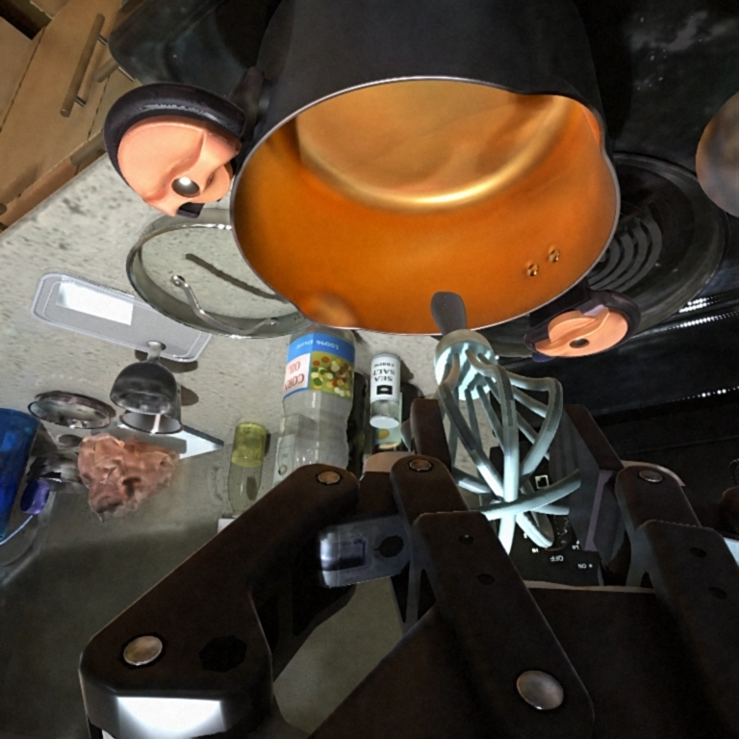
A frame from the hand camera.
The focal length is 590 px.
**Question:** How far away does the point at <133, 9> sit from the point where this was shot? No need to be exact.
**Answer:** 0.38 meters

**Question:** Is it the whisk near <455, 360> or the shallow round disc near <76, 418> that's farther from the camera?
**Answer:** the shallow round disc

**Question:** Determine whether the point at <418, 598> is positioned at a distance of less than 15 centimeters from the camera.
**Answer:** yep

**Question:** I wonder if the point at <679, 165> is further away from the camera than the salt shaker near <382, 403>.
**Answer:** nope

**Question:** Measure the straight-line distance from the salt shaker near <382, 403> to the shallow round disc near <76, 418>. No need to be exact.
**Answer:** 0.66 meters

